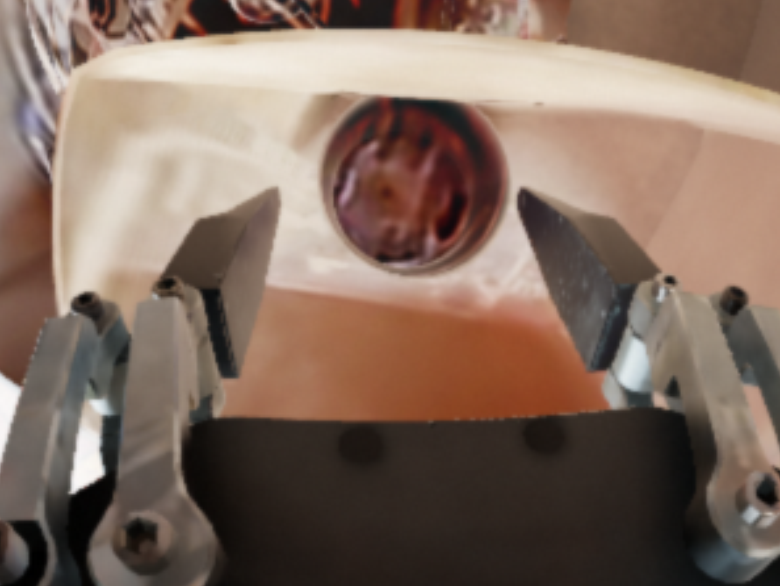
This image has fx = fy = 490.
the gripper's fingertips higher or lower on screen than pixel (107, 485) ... higher
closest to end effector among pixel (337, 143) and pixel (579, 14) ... pixel (337, 143)
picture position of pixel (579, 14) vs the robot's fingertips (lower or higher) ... higher
